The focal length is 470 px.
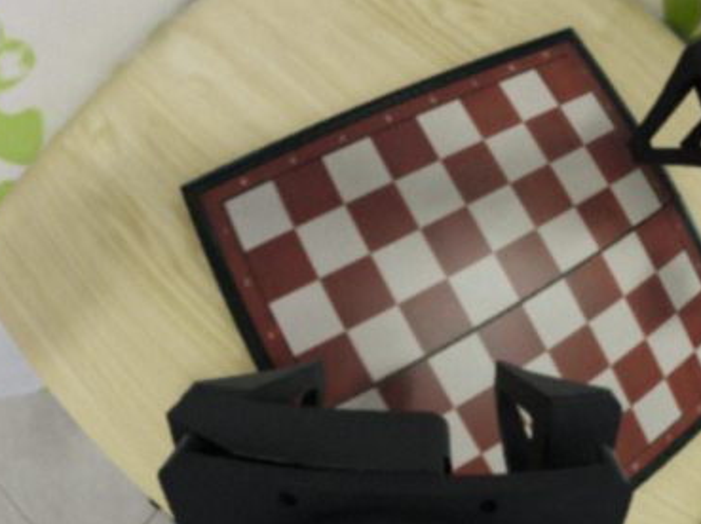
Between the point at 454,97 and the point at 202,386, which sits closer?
the point at 202,386

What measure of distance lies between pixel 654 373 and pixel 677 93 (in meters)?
0.194

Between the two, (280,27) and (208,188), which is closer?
(208,188)

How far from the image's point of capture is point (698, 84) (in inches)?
6.87

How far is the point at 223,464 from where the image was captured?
0.311ft

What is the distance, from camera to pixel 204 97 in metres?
0.331

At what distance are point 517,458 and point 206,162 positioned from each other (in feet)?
0.901

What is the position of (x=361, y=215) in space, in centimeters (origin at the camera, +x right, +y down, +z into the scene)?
(0.7, -2.9, 29.3)

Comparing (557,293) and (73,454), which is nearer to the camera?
(557,293)

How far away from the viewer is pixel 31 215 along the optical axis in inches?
12.44

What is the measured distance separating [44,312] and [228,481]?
296 mm

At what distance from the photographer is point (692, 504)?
285 millimetres

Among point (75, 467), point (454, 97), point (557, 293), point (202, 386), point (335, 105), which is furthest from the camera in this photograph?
point (75, 467)

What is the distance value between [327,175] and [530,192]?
0.135 meters

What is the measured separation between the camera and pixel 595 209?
29.3cm

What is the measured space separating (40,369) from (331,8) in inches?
14.24

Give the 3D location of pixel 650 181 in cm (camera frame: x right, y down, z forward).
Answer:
(22.2, -5.5, 29.7)

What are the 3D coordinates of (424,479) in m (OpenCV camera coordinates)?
(0.013, 0.044, 0.088)

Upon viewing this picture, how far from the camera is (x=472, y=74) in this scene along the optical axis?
0.309 m

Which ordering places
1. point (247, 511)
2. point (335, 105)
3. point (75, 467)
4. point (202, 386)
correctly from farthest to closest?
point (75, 467), point (335, 105), point (202, 386), point (247, 511)

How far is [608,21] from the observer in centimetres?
35.1

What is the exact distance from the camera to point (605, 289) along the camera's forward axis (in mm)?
285

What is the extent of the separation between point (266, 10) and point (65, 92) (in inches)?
6.92
